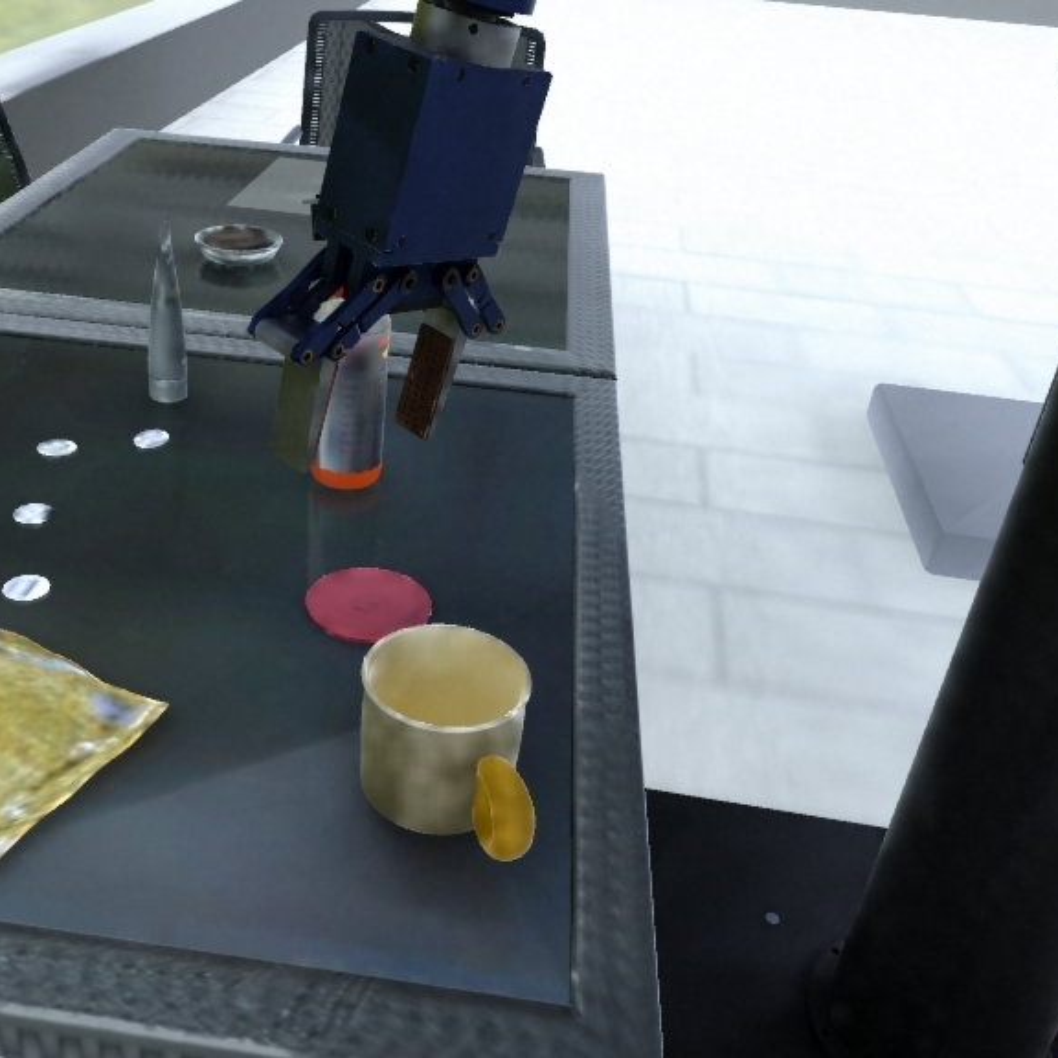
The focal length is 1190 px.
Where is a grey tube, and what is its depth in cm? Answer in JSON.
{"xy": [164, 315], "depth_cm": 104.5}
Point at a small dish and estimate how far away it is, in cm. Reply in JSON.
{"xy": [259, 241], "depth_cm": 144.7}
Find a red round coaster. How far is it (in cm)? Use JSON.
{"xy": [359, 608], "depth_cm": 82.6}
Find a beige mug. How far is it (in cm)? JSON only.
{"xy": [449, 741], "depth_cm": 61.3}
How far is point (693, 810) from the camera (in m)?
1.193
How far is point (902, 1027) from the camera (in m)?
0.898
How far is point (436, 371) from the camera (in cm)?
57.2
